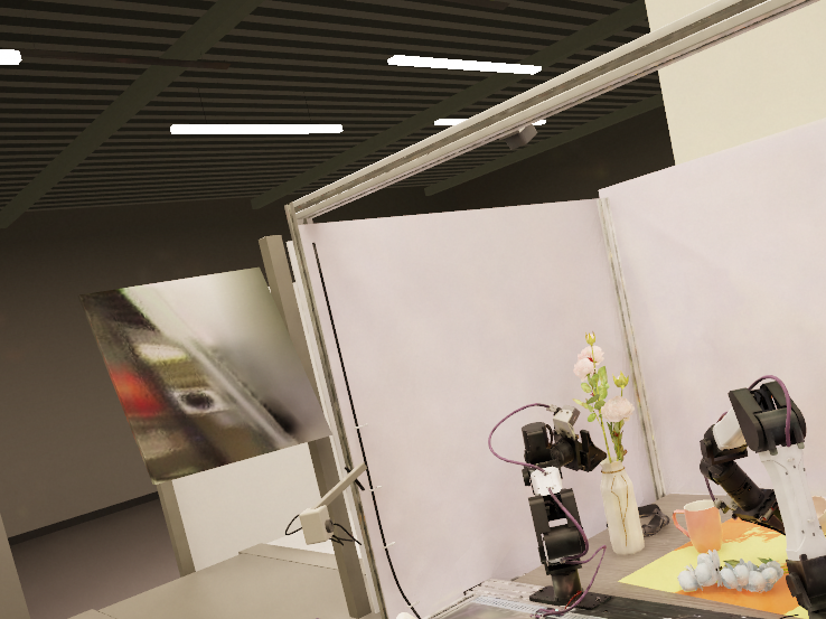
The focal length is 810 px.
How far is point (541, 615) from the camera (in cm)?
173.8
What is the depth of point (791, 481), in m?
1.384
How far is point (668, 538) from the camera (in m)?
2.089
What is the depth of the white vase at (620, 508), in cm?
205.4
